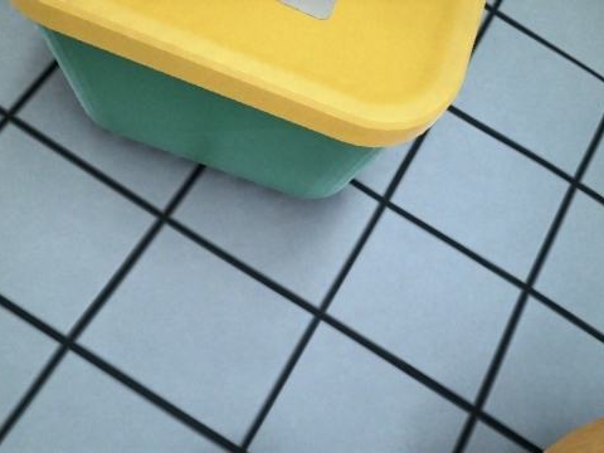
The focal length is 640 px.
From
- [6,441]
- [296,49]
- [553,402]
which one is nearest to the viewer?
[296,49]

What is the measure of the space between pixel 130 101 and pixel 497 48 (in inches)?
4.72

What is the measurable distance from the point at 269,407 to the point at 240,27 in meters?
0.088

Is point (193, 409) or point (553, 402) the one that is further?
point (553, 402)

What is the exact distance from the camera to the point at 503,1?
206 mm

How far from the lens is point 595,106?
20.0 cm

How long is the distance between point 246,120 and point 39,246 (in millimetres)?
64

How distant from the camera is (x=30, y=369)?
144 millimetres

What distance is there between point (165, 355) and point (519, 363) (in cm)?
9.3

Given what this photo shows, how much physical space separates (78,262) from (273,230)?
4.9 cm

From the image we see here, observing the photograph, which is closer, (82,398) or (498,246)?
(82,398)

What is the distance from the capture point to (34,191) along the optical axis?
0.522 feet

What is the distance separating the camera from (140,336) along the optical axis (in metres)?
0.152

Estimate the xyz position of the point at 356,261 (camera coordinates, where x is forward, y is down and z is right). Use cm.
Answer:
(17.2, 0.9, 1.5)

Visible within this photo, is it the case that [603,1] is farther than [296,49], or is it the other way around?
[603,1]

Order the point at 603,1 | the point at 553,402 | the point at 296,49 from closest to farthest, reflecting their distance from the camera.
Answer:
the point at 296,49, the point at 553,402, the point at 603,1

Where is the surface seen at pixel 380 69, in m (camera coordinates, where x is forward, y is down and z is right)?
(0.117, -0.028, 0.014)

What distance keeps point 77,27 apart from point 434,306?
0.364 ft

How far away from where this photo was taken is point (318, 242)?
0.171 meters

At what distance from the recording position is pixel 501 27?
0.668ft

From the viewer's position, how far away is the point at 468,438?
0.535ft

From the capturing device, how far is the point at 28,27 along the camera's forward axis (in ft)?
0.561

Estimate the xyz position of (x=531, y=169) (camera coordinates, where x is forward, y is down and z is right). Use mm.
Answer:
(191, -17, 68)
